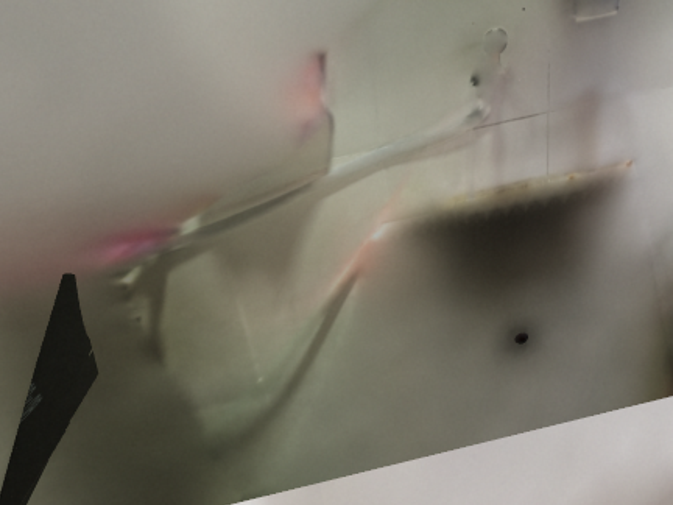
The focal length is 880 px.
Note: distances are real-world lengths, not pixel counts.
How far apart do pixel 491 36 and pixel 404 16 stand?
6.79 inches

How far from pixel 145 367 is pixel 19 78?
692 millimetres

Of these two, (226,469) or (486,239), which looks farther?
(226,469)

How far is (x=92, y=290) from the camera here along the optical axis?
1733 millimetres

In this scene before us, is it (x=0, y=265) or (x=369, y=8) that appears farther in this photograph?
(x=0, y=265)

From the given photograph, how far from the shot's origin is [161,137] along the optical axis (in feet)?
5.124

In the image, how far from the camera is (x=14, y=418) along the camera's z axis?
6.212 feet

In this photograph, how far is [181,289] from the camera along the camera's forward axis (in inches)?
69.77

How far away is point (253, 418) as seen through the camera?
2.032 m

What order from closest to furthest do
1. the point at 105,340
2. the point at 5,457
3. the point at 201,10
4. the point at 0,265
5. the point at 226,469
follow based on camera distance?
the point at 201,10
the point at 0,265
the point at 105,340
the point at 5,457
the point at 226,469

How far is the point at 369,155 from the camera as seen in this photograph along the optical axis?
65.60 inches

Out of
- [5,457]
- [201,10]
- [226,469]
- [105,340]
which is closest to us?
[201,10]

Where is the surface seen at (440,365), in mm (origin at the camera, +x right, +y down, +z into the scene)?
(240, 260, 2047)

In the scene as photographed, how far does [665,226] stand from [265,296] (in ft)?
2.919

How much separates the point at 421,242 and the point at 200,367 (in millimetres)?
546

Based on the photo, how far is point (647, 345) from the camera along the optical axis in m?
2.144

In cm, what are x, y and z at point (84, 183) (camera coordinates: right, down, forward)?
(-45.4, -12.6, 158.7)

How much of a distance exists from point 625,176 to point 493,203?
11.36 inches

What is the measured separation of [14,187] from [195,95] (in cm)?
36.5

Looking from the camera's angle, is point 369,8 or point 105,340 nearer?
point 369,8

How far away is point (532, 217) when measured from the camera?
183.4cm

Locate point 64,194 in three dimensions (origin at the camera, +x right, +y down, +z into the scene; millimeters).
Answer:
(-492, -107, 1593)

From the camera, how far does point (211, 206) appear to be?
166.8cm
